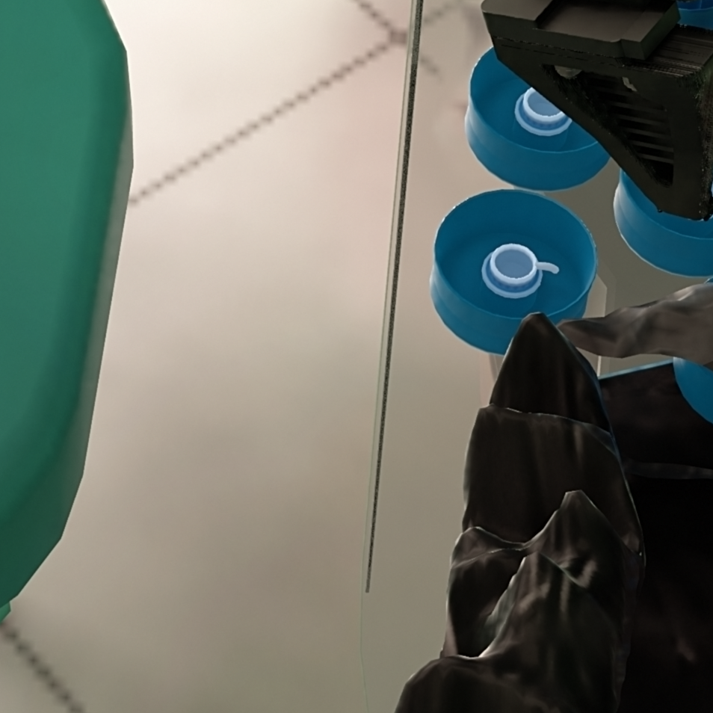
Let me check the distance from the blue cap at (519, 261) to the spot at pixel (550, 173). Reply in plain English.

The distance is about 4.2 cm.

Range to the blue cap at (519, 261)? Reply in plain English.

Looks like 99.2 cm.

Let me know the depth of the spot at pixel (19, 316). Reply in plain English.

100.2 cm, roughly.

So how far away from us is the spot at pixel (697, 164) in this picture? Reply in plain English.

Roughly 77.9 cm from the viewpoint.

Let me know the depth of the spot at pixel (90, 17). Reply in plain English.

That's 108.3 cm.

